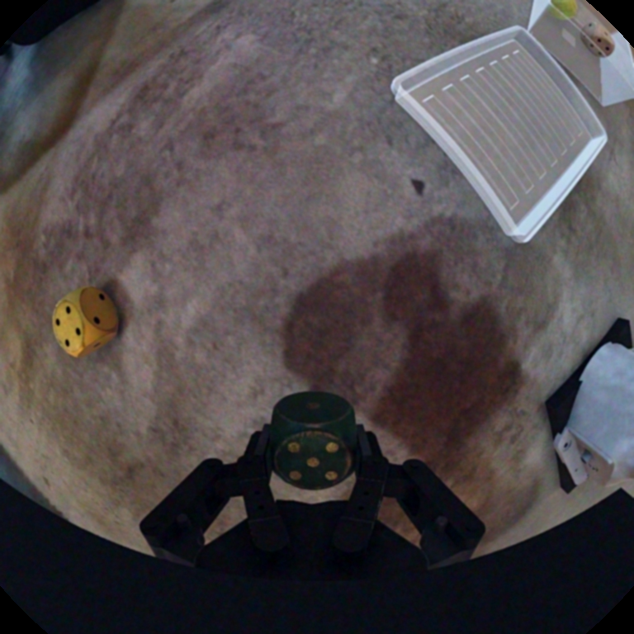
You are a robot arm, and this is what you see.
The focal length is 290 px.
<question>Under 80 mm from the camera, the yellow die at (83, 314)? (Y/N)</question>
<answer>N</answer>
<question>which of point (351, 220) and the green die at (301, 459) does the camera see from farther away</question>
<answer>My answer is point (351, 220).</answer>
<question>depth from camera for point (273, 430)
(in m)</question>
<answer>0.151 m.</answer>
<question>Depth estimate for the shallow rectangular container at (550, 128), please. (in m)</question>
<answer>Approximately 0.192 m.</answer>
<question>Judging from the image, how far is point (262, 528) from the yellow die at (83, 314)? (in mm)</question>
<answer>Estimated: 213 mm.</answer>
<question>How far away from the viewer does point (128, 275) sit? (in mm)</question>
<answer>Point (128, 275) sits about 222 mm away.</answer>
